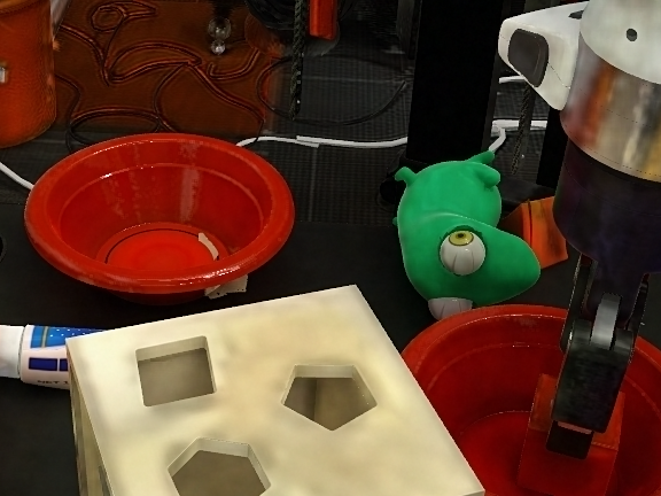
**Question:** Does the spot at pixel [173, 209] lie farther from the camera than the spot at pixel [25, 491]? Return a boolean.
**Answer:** true

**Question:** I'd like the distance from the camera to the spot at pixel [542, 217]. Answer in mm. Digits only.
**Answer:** 821

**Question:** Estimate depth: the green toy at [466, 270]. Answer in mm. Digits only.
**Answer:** 739

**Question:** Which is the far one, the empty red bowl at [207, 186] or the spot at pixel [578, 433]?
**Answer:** empty red bowl at [207, 186]

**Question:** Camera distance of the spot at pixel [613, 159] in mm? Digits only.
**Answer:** 511

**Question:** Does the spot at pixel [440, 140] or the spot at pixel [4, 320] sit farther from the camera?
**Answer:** spot at pixel [440, 140]

